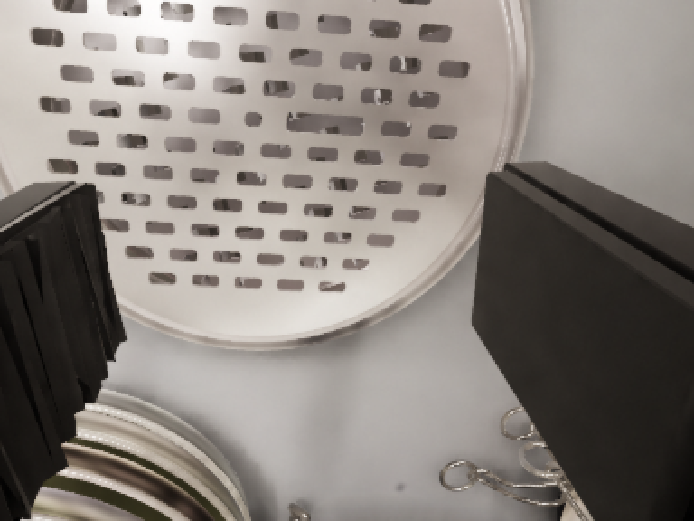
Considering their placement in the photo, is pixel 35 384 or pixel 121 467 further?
pixel 121 467

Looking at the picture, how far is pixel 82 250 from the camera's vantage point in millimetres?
69

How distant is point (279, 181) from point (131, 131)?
0.130 feet

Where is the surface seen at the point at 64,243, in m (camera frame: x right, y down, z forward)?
(-0.037, -0.002, 0.063)

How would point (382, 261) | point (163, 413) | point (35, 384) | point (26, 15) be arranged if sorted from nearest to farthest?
point (35, 384)
point (26, 15)
point (382, 261)
point (163, 413)

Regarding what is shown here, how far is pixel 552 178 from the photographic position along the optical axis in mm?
71

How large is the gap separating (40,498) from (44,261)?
0.397 ft

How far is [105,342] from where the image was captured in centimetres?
7.7

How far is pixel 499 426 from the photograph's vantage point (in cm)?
20.6

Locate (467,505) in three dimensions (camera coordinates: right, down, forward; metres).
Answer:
(0.051, 0.104, 0.222)

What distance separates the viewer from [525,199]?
0.219 ft

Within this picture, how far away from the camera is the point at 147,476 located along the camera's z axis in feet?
0.517

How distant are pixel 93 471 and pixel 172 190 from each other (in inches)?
3.49

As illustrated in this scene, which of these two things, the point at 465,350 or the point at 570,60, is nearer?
the point at 570,60

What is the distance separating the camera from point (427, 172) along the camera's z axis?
0.138m

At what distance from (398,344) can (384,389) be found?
0.020m

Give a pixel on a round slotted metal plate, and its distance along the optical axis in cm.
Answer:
(15, 114), 12.0 cm

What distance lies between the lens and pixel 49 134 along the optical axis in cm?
12.3
